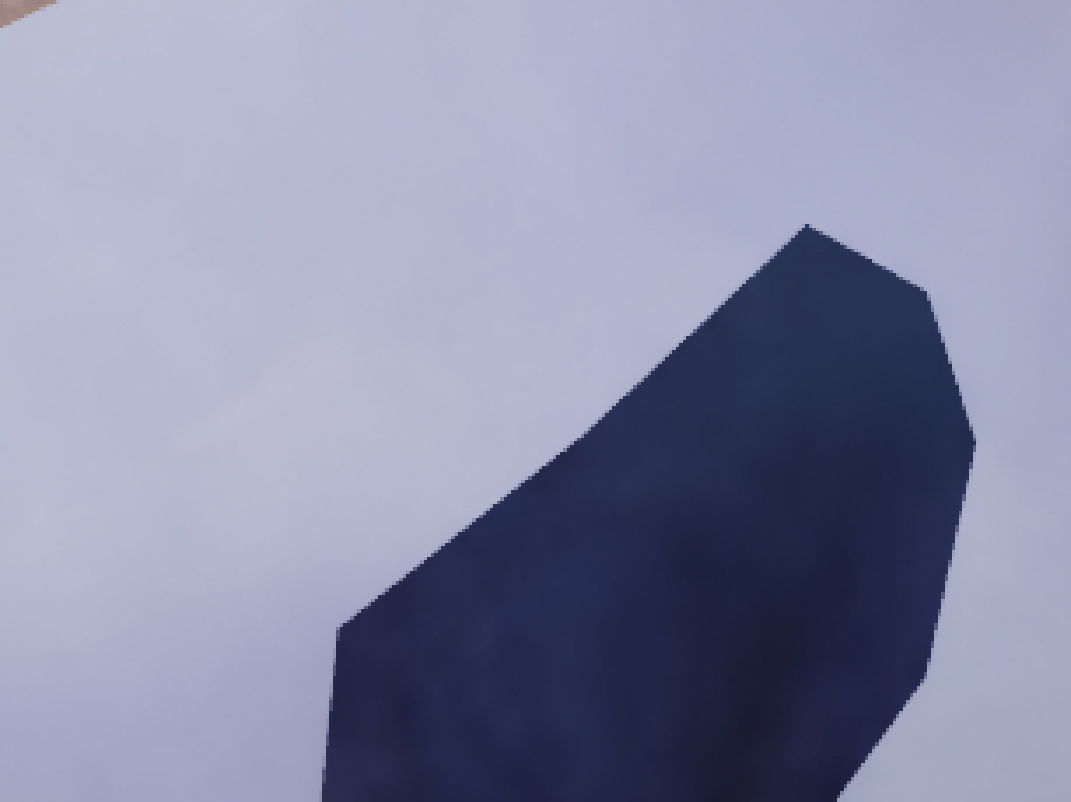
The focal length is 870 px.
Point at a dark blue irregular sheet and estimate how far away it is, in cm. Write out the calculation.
Location: (785, 576)
Endpoints: (474, 522), (881, 737)
Apparent size = √((881 − 474)² + (737 − 522)²) = 460 px
Physical size ≈ 12.0 cm
Depth = focal length × physical size ÷ apparent size = 870 × 12.0 ÷ 460 = 22.7 cm
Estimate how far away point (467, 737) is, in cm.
21.4
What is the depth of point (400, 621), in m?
0.225
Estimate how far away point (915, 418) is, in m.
0.228
